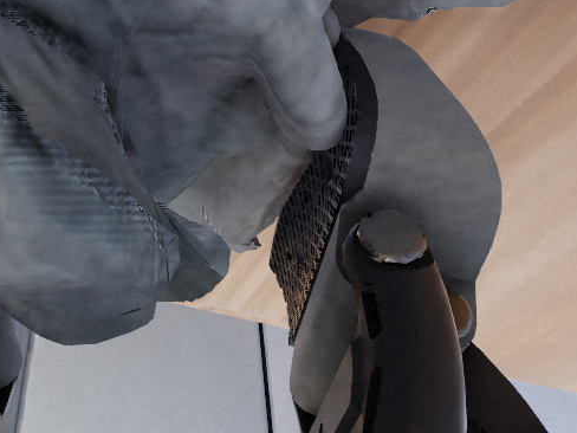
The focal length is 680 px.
What's the camera depth reading for the spot at <532, 19>? Answer: around 17.2 centimetres
Of the spot at <131, 241> and the spot at <324, 15>, which lies nearer to the camera? Answer: the spot at <131, 241>
Depth to the spot at <286, 96>, please. Answer: around 8.4 centimetres
i need the depth for the spot at <414, 355> Answer: around 7.2 centimetres
Report the point-to-point distance between the spot at <286, 96> and the spot at <414, 355>. Answer: around 3.3 centimetres
Say whether the spot at <527, 124> sits closer to the lens than the spot at <348, 357> does. Return a boolean. Answer: false
